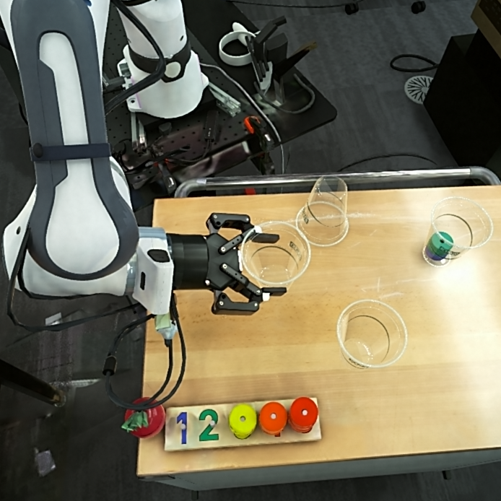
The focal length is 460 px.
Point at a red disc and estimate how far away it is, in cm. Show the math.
Pixel: (308, 419)
Endpoints: (303, 397), (303, 427)
Apparent size = 427 − 397 = 30 px
Actual size ≈ 3.7 cm
Distance from the camera = focal length × actual size ÷ apparent size = 460 × 3.7 ÷ 30 = 56.7 cm
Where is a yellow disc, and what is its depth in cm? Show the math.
Pixel: (237, 413)
Endpoints: (242, 404), (242, 433)
Apparent size = 433 − 404 = 29 px
Actual size ≈ 3.7 cm
Distance from the camera = focal length × actual size ÷ apparent size = 460 × 3.7 ÷ 29 = 58.7 cm
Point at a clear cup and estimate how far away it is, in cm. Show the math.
Pixel: (280, 247)
Endpoints: (251, 229), (298, 277)
Apparent size = √((298 − 251)² + (277 − 229)²) = 67 px
Actual size ≈ 9.4 cm
Distance from the camera = focal length × actual size ÷ apparent size = 460 × 9.4 ÷ 67 = 64.5 cm
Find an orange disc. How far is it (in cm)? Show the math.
Pixel: (270, 423)
Endpoints: (273, 402), (273, 432)
Apparent size = 432 − 402 = 30 px
Actual size ≈ 3.7 cm
Distance from the camera = focal length × actual size ÷ apparent size = 460 × 3.7 ÷ 30 = 56.7 cm
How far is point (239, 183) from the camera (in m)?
0.890
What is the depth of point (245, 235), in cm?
64.6
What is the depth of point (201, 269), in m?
0.583
